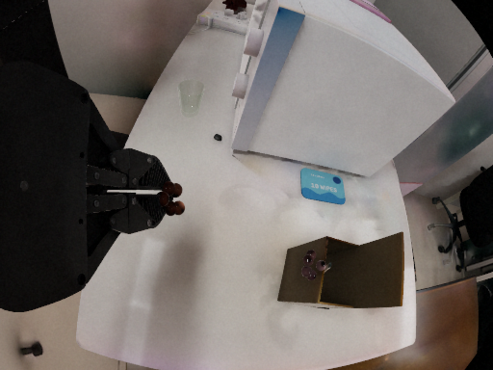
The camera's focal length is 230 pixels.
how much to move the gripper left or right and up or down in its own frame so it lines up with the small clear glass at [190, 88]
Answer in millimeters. Left 42 mm / up 198 mm.
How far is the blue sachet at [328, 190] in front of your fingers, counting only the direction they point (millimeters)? 226 mm.
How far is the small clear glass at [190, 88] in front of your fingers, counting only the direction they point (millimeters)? 179 mm.
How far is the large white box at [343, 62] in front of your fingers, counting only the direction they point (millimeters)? 35 mm.
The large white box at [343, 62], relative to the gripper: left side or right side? Right.
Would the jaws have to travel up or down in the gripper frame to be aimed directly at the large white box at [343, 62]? Up.
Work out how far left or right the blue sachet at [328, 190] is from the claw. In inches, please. Right 8.3 in.
